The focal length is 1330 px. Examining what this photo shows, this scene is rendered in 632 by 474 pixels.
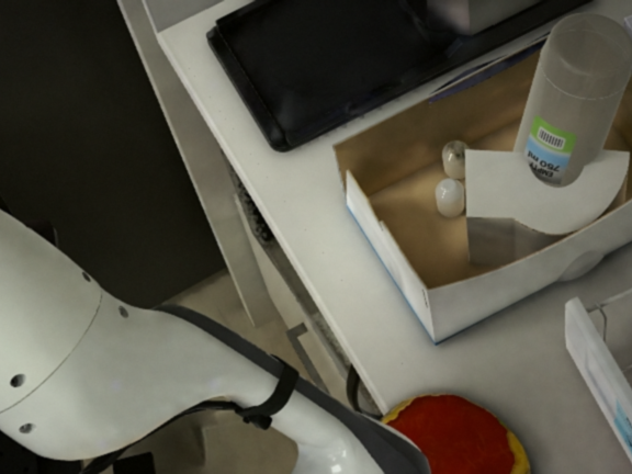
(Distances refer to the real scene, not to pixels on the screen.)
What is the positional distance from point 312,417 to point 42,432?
196 mm

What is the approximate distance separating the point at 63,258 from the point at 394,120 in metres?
0.670

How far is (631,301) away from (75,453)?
767mm

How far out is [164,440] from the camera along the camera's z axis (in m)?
2.356

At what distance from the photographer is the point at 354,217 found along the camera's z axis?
59.42 inches

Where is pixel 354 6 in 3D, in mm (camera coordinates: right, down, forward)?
(48, -288, 1660)

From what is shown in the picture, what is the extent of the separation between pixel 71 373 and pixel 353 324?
2.229ft

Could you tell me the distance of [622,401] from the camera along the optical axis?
1225mm

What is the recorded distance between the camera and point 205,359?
0.865 metres

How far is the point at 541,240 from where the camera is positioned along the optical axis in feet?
4.494

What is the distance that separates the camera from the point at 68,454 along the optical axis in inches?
32.53

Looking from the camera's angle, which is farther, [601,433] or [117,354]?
[601,433]

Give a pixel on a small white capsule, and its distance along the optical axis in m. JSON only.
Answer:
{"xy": [448, 198], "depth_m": 1.464}

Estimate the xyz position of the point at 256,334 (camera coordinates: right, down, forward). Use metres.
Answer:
(-0.110, 0.178, 2.438)

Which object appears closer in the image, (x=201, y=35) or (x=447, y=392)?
(x=447, y=392)

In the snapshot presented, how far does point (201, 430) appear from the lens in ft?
7.729

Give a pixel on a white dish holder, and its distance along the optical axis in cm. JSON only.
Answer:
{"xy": [622, 407], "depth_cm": 123.0}

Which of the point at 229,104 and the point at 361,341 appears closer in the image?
the point at 361,341

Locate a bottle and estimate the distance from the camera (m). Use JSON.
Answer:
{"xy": [574, 70], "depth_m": 1.267}

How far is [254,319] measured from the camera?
241.2 centimetres
